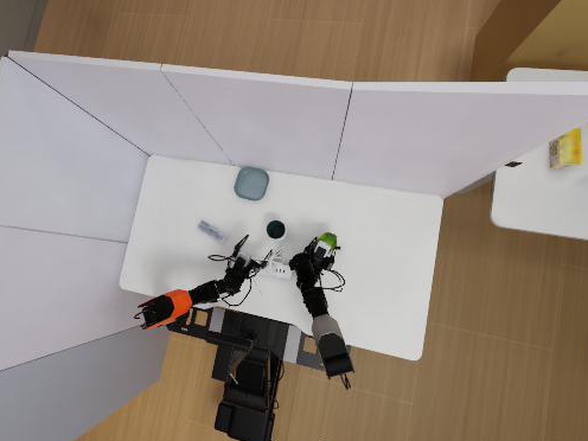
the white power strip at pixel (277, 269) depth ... 1.32 m
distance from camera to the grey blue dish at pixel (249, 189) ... 1.40 m
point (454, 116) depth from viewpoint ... 0.75 m
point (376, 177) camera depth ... 1.25 m
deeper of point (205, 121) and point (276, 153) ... Point (276, 153)
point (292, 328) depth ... 1.42 m
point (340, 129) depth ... 0.87 m
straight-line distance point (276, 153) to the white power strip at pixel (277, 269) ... 0.44 m
